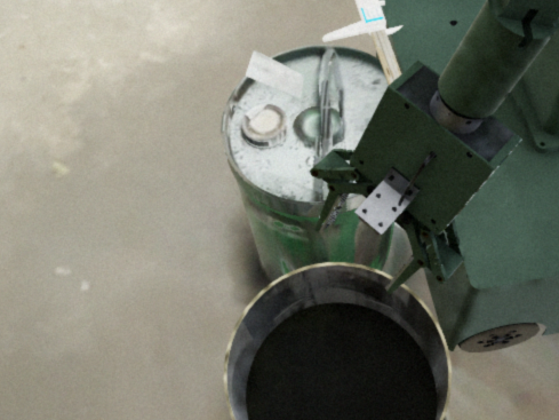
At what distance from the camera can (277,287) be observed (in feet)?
3.26

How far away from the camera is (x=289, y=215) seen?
3.137 feet

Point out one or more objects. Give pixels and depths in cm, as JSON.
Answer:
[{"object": "open drum", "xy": [324, 406], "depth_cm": 103.5}]

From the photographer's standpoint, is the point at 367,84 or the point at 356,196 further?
the point at 367,84

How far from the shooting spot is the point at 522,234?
0.92m

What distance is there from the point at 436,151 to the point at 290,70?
0.57 metres

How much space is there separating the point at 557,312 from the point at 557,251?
162mm

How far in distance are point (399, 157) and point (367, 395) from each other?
0.61 m

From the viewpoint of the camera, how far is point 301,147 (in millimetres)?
979

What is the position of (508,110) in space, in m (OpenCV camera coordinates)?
(0.333, -0.145, 1.015)

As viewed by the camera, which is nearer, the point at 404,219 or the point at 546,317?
the point at 404,219

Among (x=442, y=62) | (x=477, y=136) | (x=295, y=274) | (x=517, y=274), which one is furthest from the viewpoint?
(x=442, y=62)

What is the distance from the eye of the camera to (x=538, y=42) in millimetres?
398

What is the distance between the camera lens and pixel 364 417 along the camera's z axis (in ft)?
3.36

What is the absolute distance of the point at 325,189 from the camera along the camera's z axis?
2.999 feet

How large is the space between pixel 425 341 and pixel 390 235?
8.31 inches

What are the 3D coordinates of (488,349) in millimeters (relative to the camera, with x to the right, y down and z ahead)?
(344, 230, 1144)

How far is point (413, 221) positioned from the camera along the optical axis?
0.56 meters
